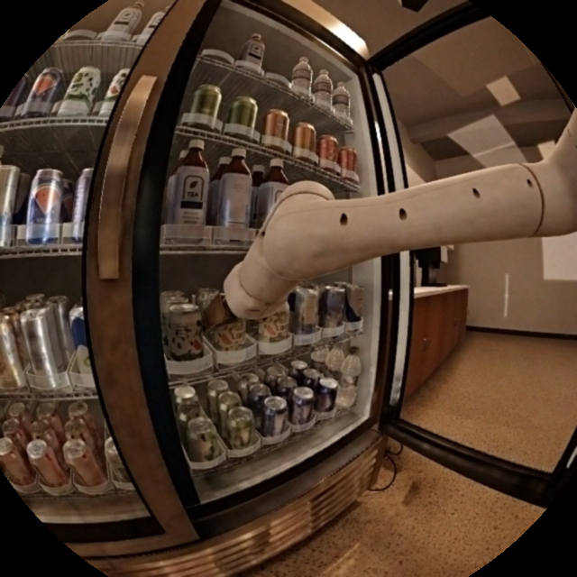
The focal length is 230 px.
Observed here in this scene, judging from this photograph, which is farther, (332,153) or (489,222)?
(332,153)

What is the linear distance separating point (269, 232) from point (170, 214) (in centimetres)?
29.4

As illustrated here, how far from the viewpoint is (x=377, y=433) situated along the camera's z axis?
66.8 centimetres

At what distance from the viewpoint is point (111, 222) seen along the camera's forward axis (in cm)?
18.9

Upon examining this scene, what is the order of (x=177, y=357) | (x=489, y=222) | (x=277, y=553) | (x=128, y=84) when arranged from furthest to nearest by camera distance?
(x=277, y=553), (x=177, y=357), (x=128, y=84), (x=489, y=222)

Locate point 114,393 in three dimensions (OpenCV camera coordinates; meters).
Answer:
(-0.216, 0.130, 0.214)

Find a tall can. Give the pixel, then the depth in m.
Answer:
(307, 309), 0.528 m

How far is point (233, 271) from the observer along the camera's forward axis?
323 millimetres

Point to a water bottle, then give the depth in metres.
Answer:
[338, 102], 0.631 metres

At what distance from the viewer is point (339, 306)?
0.593 meters

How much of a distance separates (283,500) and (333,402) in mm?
316

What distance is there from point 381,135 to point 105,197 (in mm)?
763

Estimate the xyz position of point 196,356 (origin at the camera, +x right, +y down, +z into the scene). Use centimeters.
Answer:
(-16.1, 12.0, 37.9)

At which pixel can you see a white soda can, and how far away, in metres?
(184, 335), 0.359 metres

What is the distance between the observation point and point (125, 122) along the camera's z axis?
170 millimetres

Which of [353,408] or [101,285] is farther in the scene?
[353,408]

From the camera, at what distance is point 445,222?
17.0 centimetres

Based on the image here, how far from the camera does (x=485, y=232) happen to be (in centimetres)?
16.5

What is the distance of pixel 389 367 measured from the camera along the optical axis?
63.4 centimetres

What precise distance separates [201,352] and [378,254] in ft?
1.104
